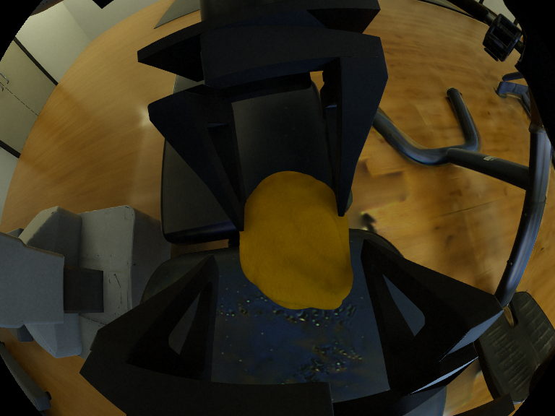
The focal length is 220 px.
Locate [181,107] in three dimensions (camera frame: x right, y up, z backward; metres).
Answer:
(-0.036, 0.038, -0.071)

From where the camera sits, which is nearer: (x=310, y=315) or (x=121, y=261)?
(x=310, y=315)

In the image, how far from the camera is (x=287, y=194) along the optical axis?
0.387ft

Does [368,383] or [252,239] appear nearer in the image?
[252,239]

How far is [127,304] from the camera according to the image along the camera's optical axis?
416 millimetres

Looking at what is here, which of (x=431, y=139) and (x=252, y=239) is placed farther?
(x=431, y=139)

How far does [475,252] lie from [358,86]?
2.934ft

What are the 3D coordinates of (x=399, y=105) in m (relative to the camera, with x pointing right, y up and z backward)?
(0.549, 0.461, -0.792)

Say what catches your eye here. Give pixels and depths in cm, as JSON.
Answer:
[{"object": "yellow cloth", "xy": [284, 211], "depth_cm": 11.5}]

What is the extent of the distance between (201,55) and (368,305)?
0.769 feet

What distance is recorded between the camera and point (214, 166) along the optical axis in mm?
90

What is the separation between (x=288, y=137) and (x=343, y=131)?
0.181 meters

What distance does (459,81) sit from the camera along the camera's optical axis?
32.45 inches

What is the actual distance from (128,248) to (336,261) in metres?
0.555

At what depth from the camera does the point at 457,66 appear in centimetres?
87.5

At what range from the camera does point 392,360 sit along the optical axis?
71 millimetres

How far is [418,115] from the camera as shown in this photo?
0.766m

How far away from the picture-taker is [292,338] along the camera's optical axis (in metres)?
0.188
